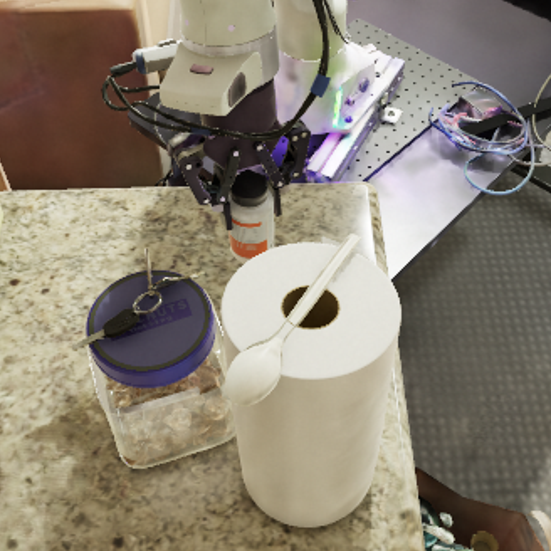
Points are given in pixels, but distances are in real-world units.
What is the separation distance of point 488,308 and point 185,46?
1.553 meters

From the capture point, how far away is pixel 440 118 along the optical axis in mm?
1427

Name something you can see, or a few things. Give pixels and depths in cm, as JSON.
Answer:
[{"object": "white paper towel roll", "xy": [351, 356], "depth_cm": 58.8}]

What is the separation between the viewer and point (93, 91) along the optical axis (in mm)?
1969

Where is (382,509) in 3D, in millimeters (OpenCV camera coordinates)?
(104, 229, 811)

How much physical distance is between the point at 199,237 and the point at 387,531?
42.3 centimetres

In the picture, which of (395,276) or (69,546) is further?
(395,276)

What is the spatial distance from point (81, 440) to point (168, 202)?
0.339 meters

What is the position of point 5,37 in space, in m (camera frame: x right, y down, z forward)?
(-0.607, -0.535, 1.843)

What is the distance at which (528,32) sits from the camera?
1633 mm

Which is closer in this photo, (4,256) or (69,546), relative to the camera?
(69,546)

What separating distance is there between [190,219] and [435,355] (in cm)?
115.0

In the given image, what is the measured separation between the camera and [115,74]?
81.5 cm

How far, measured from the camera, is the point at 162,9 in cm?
219.2

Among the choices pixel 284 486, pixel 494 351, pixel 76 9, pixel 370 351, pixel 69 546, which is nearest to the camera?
pixel 370 351

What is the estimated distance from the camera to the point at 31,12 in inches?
70.65

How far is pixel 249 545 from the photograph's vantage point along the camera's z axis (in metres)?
0.793

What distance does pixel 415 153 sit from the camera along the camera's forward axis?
1.430m
